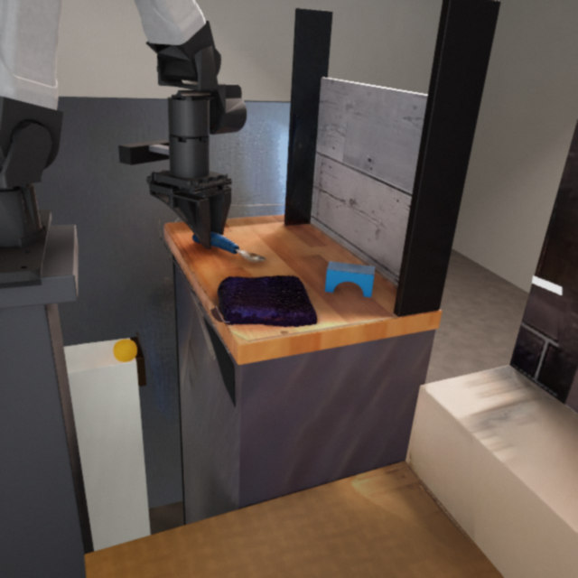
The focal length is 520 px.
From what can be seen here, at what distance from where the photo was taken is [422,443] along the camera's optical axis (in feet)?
2.233

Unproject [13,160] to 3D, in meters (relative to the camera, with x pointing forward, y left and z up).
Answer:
(0.503, 0.266, 0.124)

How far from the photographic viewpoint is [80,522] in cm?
67.5

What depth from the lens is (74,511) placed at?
0.661 metres

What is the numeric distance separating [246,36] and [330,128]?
178.1 centimetres

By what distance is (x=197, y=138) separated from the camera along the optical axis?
2.354 feet

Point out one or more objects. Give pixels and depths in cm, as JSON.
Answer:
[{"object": "blue toy", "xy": [337, 271], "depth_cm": 64.5}, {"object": "spoon", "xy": [222, 244], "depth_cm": 75.3}, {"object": "folded purple cloth", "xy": [281, 298], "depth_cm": 61.3}]

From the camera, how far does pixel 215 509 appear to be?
0.773 m

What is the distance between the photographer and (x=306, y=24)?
2.529 ft

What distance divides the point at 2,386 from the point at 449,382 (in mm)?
529

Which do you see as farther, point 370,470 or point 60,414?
point 370,470

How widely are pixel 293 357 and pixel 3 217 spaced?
33.2 centimetres

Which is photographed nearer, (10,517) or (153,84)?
(10,517)

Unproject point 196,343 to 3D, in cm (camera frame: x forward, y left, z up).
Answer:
(75.4, 13.4, -7.9)

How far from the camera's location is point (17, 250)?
0.533m

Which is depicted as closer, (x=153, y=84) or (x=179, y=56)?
(x=179, y=56)

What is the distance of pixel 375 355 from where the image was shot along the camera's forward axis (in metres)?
0.622

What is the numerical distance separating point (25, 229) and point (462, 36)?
0.475m
